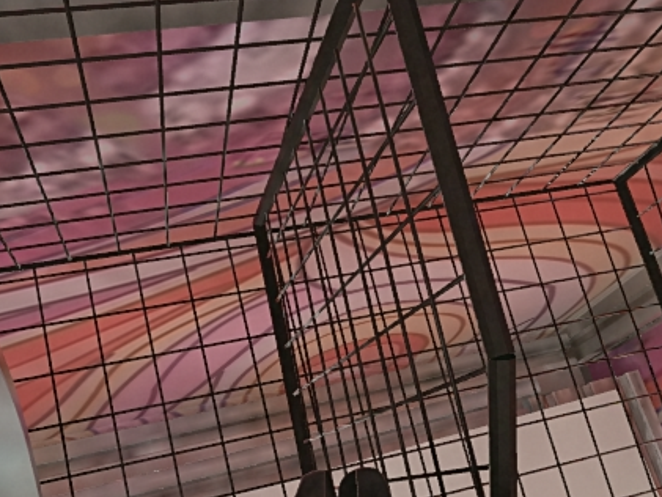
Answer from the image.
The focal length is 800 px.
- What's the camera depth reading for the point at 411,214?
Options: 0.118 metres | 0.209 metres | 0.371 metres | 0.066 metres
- 0.118 metres
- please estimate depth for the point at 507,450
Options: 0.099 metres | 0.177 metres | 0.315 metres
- 0.099 metres
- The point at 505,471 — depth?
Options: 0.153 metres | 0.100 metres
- 0.100 metres
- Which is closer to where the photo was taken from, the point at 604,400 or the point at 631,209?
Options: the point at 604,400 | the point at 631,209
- the point at 631,209
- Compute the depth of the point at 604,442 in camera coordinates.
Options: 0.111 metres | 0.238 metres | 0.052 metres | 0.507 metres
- 0.507 metres
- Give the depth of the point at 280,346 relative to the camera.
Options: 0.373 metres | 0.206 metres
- 0.206 metres
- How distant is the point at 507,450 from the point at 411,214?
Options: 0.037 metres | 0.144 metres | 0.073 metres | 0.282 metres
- 0.037 metres
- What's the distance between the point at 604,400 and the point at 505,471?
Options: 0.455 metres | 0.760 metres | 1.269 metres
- 0.455 metres
